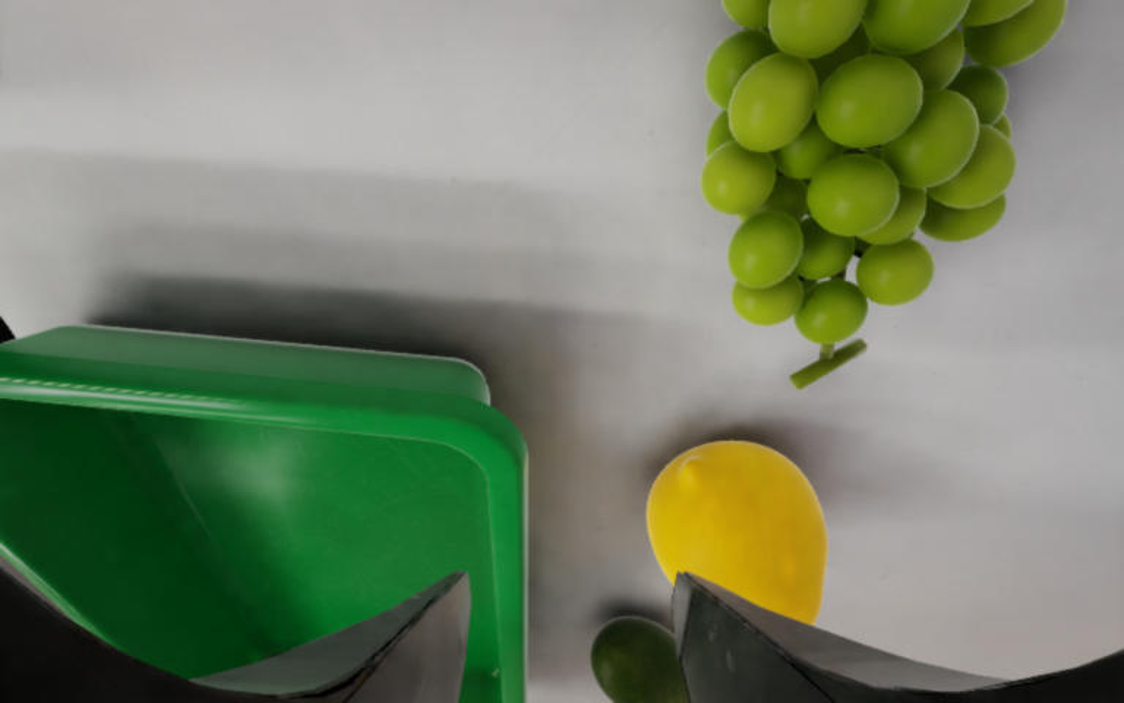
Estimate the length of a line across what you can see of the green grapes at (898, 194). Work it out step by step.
True size ≈ 6.9 cm
Edge pixels: (702, 194), (1005, 194)
Apparent size = 1005 - 702 = 303 px
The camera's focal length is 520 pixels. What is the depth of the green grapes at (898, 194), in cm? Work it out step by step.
Depth = focal length × true size / apparent size = 520 × 6.9 / 303 = 11.8 cm
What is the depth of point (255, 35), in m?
0.163
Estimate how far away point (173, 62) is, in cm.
17.0
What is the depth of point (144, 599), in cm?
31.5
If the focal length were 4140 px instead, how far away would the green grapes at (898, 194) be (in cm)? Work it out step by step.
Depth = focal length × true size / apparent size = 4140 × 6.9 / 303 = 94.3 cm
